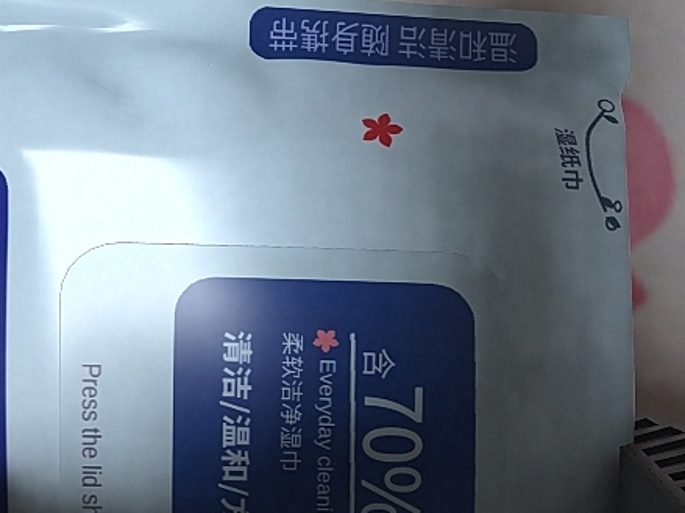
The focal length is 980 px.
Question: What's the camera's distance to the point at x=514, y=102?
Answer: 149 mm

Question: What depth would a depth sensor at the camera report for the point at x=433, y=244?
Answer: 143 mm

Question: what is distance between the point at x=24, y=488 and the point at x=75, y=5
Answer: 73 mm

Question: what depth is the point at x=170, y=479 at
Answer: 144 mm

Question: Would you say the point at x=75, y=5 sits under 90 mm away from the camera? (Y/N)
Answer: N

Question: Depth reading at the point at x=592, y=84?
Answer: 152 mm

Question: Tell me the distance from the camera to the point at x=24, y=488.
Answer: 145 mm

